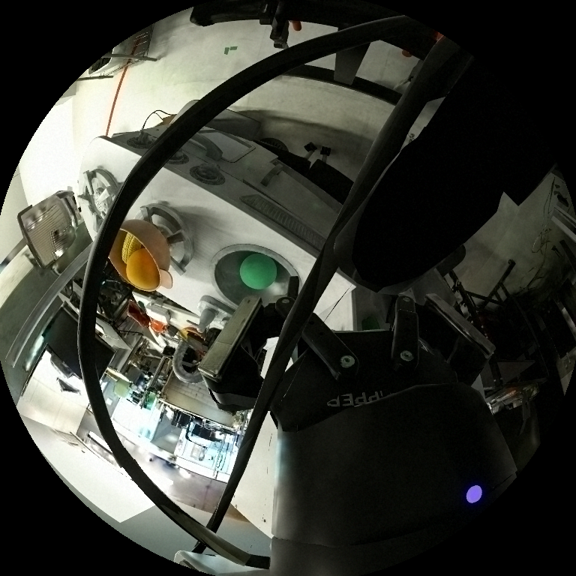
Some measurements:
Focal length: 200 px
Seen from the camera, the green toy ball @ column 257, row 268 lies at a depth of thirty-two centimetres.
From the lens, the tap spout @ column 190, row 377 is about thirty-one centimetres away.
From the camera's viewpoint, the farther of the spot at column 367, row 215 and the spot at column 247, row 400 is the spot at column 247, row 400.
